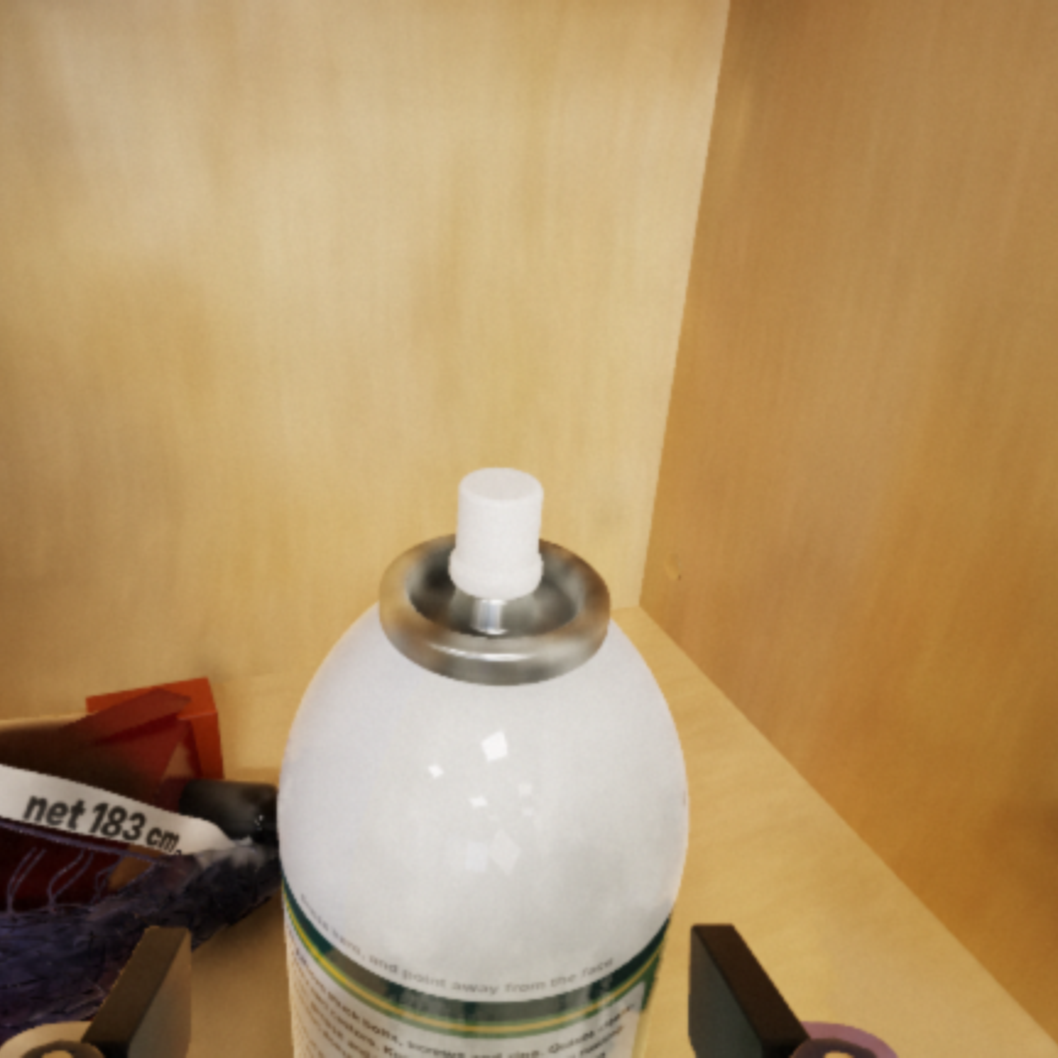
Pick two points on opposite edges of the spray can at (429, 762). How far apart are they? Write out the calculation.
Real size ≈ 5.8 cm
Endpoints: (281, 762), (682, 762)
Apparent size = 682 - 281 = 401 px
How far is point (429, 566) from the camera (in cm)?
14.7
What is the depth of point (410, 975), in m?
0.133
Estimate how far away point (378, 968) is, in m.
0.135
